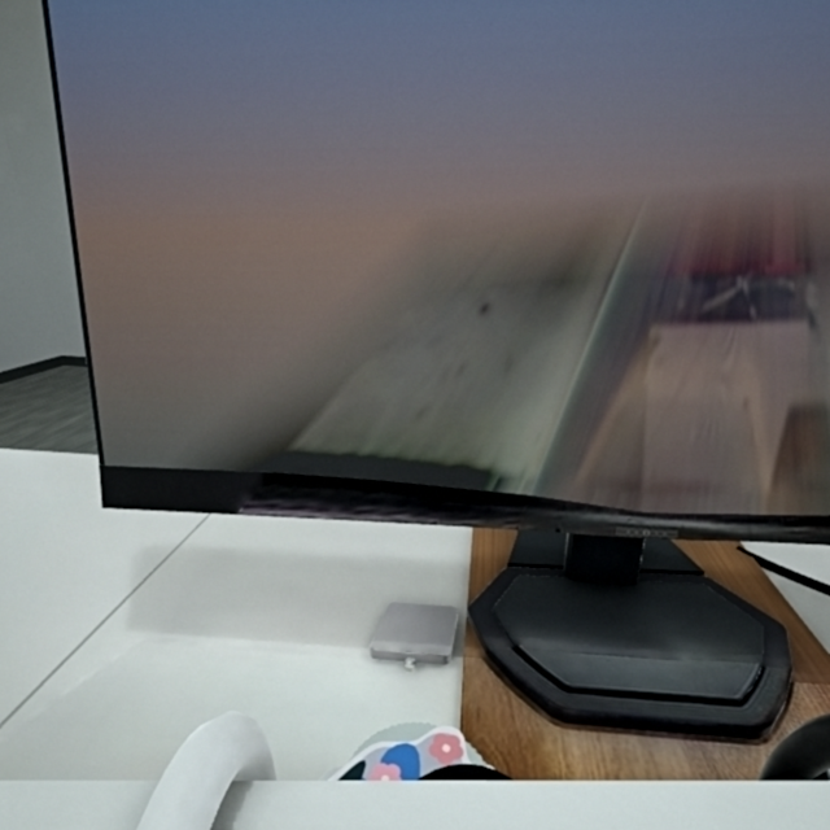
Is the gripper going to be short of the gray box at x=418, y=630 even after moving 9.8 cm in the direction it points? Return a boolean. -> true
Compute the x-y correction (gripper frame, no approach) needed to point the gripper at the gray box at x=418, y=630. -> 0.4 cm to the right and 14.1 cm down
